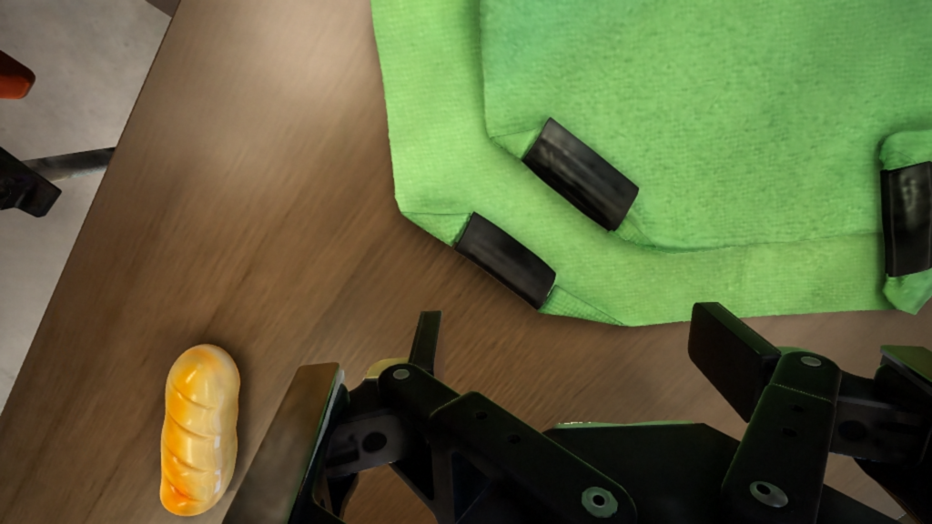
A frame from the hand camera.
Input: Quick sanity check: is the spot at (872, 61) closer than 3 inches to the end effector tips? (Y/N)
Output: N.
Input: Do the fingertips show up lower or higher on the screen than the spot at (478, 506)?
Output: Higher.
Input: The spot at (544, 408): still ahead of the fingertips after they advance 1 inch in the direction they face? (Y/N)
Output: Y.
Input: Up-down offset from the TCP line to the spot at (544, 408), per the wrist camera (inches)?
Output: 2.9 inches down.
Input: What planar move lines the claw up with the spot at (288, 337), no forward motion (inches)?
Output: 4.8 inches to the left / 1.2 inches down.
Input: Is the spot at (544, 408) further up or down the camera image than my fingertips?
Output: Down.
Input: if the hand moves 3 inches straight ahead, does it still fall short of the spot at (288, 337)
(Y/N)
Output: N.
